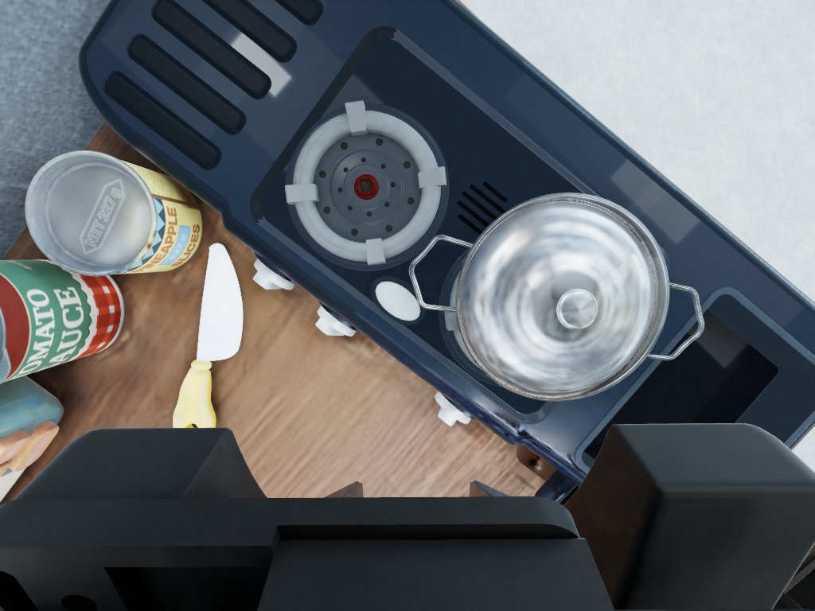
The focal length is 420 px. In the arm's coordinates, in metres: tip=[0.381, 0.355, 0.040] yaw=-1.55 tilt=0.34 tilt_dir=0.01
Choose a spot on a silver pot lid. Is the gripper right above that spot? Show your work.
Silver pot lid: at (572, 275)
Spot straight below the gripper: (413, 384)
Error right in the picture: about 0.069 m
Error up in the picture: about 0.078 m
Picture right, in the arm's axes = (cos(yaw), sin(yaw)) = (cos(-1.55), sin(-1.55)) = (0.021, -1.000)
Picture up, in the arm's axes = (-sin(yaw), cos(yaw)) = (1.000, 0.021)
Move = error right * picture right + error up * picture up = 0.069 * (0.021, -1.000) + 0.078 * (1.000, 0.021) = (0.079, -0.067) m
Goal = tip + move = (0.381, 0.355) + (0.079, -0.067) = (0.460, 0.288) m
Length of the move = sqrt(0.079^2 + (-0.067)^2) = 0.104 m
Lined up (within 0.02 m)? 0.104 >= 0.02, so no
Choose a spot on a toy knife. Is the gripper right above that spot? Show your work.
Toy knife: at (217, 317)
Spot straight below the gripper: (413, 384)
Error right in the picture: about -0.128 m
Error up in the picture: about 0.049 m
Picture right, in the arm's axes = (cos(yaw), sin(yaw)) = (cos(-1.55), sin(-1.55)) = (0.021, -1.000)
Picture up, in the arm's axes = (-sin(yaw), cos(yaw)) = (1.000, 0.021)
Move = error right * picture right + error up * picture up = -0.128 * (0.021, -1.000) + 0.049 * (1.000, 0.021) = (0.046, 0.129) m
Goal = tip + move = (0.381, 0.355) + (0.046, 0.129) = (0.427, 0.484) m
Length of the move = sqrt(0.046^2 + 0.129^2) = 0.137 m
Lined up (within 0.02 m)? 0.137 >= 0.02, so no
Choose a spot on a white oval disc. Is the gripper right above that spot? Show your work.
White oval disc: at (395, 299)
Spot straight below the gripper: (413, 384)
Error right in the picture: about -0.009 m
Error up in the picture: about 0.063 m
Picture right, in the arm's axes = (cos(yaw), sin(yaw)) = (cos(-1.55), sin(-1.55)) = (0.021, -1.000)
Picture up, in the arm's axes = (-sin(yaw), cos(yaw)) = (1.000, 0.021)
Move = error right * picture right + error up * picture up = -0.009 * (0.021, -1.000) + 0.063 * (1.000, 0.021) = (0.063, 0.010) m
Goal = tip + move = (0.381, 0.355) + (0.063, 0.010) = (0.444, 0.365) m
Length of the move = sqrt(0.063^2 + 0.010^2) = 0.064 m
Lined up (within 0.02 m)? 0.064 >= 0.02, so no
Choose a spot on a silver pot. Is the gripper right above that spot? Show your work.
Silver pot: at (657, 254)
Spot straight below the gripper: (413, 384)
Error right in the picture: about 0.112 m
Error up in the picture: about 0.086 m
Picture right, in the arm's axes = (cos(yaw), sin(yaw)) = (cos(-1.55), sin(-1.55)) = (0.021, -1.000)
Picture up, in the arm's axes = (-sin(yaw), cos(yaw)) = (1.000, 0.021)
Move = error right * picture right + error up * picture up = 0.112 * (0.021, -1.000) + 0.086 * (1.000, 0.021) = (0.088, -0.110) m
Goal = tip + move = (0.381, 0.355) + (0.088, -0.110) = (0.469, 0.245) m
Length of the move = sqrt(0.088^2 + (-0.110)^2) = 0.141 m
Lined up (within 0.02 m)? 0.141 >= 0.02, so no
